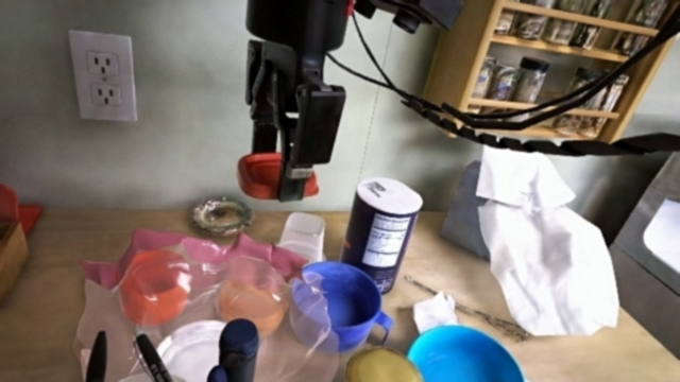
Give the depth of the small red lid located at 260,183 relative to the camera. Somewhere near 34.2 cm.
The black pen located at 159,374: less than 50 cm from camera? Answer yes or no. yes
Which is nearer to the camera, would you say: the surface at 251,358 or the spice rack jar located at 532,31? The surface at 251,358 sits closer.
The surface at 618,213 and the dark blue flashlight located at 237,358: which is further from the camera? The surface at 618,213, by depth.
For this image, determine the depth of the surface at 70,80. Around 51.2 cm.
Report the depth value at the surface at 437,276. Roughly 60.9 cm from the viewpoint.
